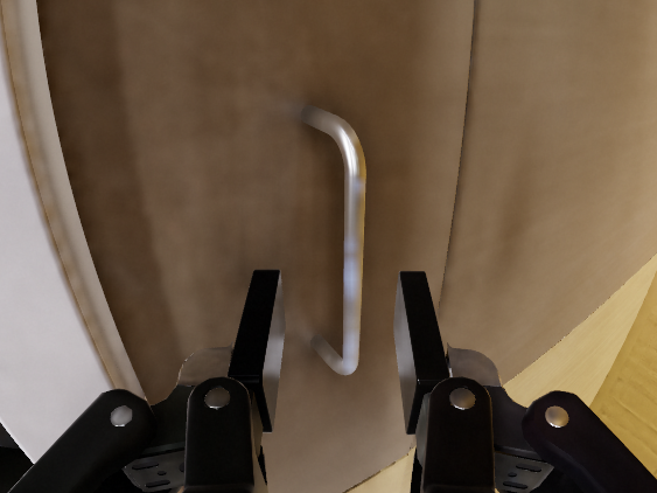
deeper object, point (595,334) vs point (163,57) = point (595,334)
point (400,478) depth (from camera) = 13 in
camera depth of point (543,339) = 15 in
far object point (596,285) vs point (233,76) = point (596,285)
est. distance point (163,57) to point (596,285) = 18 in
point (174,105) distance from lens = 5 in
